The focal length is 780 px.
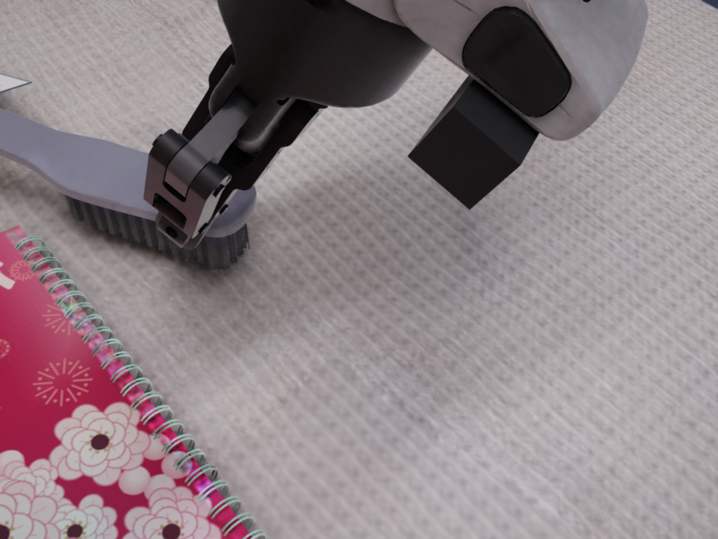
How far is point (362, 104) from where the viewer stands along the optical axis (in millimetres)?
261

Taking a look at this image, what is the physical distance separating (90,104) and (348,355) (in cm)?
23.7

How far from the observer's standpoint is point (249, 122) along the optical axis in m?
0.261

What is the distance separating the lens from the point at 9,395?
321 mm

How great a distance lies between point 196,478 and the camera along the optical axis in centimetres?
30.5

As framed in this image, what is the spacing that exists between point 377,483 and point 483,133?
0.168m

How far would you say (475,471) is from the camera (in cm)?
33.0

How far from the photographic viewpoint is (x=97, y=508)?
29.4cm

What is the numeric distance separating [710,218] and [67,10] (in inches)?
17.30

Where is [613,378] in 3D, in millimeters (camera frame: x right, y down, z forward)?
(121, 52, 369)

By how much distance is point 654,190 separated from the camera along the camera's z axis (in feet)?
1.515

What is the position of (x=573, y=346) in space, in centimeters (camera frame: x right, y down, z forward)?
(10.5, 3.7, 38.0)

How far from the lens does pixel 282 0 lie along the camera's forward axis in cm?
22.8

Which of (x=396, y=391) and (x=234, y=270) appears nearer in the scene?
(x=396, y=391)

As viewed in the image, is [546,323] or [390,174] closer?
[546,323]

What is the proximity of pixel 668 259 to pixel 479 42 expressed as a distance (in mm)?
260

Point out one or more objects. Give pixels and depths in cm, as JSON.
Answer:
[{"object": "red calendar", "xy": [69, 454], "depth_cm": 30.7}]

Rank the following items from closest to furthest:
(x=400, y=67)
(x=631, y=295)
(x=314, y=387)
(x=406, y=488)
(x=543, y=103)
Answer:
1. (x=543, y=103)
2. (x=400, y=67)
3. (x=406, y=488)
4. (x=314, y=387)
5. (x=631, y=295)
